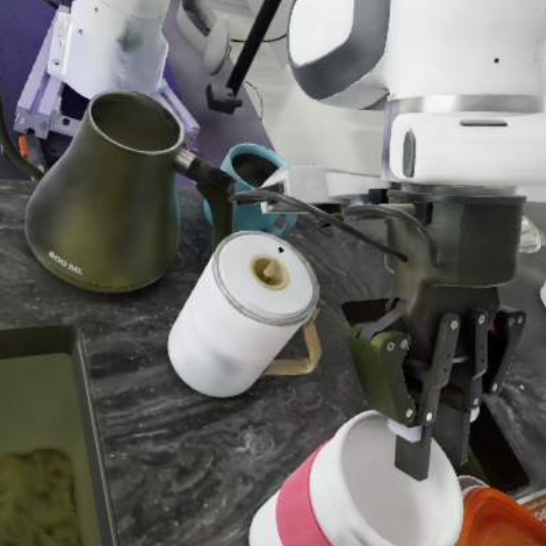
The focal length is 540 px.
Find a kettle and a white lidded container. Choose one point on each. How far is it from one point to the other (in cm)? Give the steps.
Kettle: at (126, 182), depth ≈ 44.3 cm
White lidded container: at (224, 355), depth ≈ 44.0 cm
Offset in the image plane ≈ 16.2 cm
Depth offset = 44.3 − 44.0 = 0.3 cm
Distance = √(offset in the image plane² + depth offset²) = √(16.2² + 0.3²) = 16.2 cm
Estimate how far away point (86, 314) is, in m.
0.50
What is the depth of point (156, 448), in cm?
44.3
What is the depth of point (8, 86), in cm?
81.5
